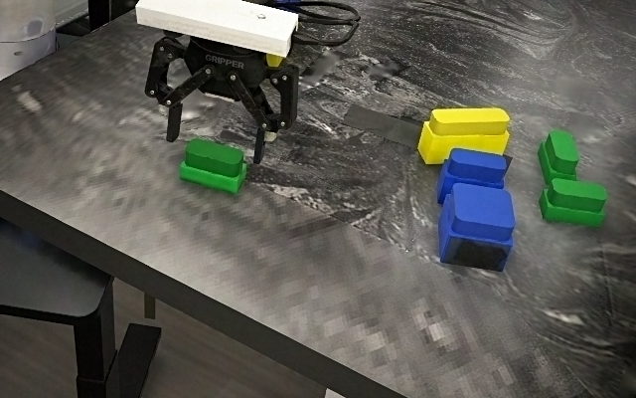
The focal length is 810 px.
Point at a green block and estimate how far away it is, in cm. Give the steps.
Position in the image: (231, 174)
Edge pixels: (185, 157), (245, 174)
Span in pixels = sqrt((245 - 185)^2 + (174 - 157)^2) = 62 px
Physical span ≈ 6.5 cm
Distance from the camera = focal length * physical span / span in pixels = 810 * 6.5 / 62 = 84.9 cm
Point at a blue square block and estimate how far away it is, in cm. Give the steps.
Position in the image: (471, 243)
Edge pixels: (470, 267), (482, 186)
Span in pixels = sqrt((482 - 470)^2 + (267 - 186)^2) = 82 px
Physical span ≈ 8.2 cm
Distance from the camera = focal length * physical span / span in pixels = 810 * 8.2 / 82 = 81.0 cm
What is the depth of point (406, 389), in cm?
66.9
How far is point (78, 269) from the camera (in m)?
0.950
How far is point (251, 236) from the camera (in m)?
0.788
